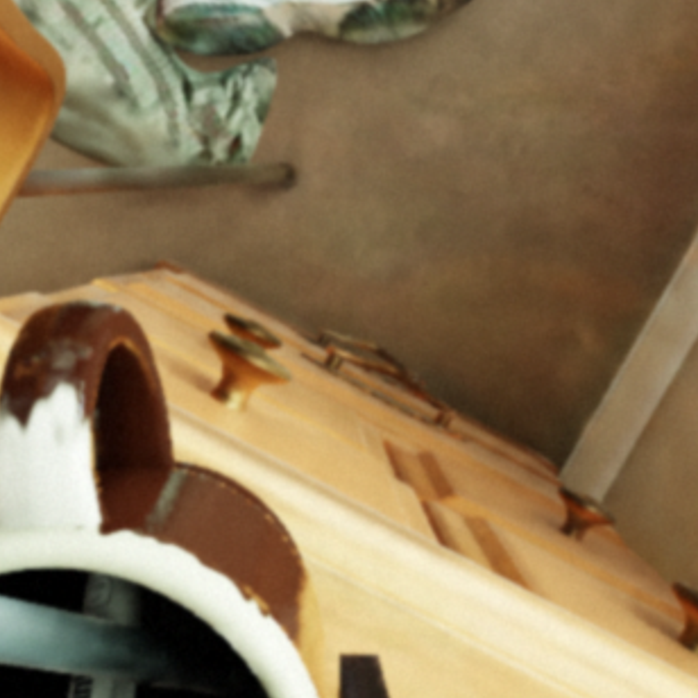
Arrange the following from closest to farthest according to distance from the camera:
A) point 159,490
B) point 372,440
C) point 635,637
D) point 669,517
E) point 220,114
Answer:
point 159,490 < point 635,637 < point 372,440 < point 669,517 < point 220,114

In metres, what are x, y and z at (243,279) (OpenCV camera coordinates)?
(-0.091, -0.059, 0.994)

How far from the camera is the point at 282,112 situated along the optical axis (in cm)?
98.3

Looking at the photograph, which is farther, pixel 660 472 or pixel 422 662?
pixel 660 472

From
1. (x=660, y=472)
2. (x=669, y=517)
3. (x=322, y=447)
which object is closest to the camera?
(x=322, y=447)

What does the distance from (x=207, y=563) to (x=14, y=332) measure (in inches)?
5.51

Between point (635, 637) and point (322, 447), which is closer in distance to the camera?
point (635, 637)

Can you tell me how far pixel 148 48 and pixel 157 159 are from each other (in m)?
0.088

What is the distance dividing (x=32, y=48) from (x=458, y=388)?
22.66 inches

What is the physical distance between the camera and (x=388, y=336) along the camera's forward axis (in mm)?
1003

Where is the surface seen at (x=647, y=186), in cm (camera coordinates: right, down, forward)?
(25.5, -13.8, 100.1)

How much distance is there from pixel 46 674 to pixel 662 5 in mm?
899

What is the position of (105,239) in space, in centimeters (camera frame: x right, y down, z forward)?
(-21.0, -9.4, 98.6)

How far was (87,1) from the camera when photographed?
36.63 inches

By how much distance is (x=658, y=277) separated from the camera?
1008mm

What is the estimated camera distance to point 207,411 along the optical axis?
35.1 cm

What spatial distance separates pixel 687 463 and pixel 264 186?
1.382ft

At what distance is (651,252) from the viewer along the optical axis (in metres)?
1.006

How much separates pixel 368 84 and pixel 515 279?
208 millimetres

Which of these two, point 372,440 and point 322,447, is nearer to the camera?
point 322,447

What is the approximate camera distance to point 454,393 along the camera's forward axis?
1.010 meters

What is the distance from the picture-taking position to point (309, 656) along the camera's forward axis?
0.171 meters

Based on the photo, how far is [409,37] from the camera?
0.982 m
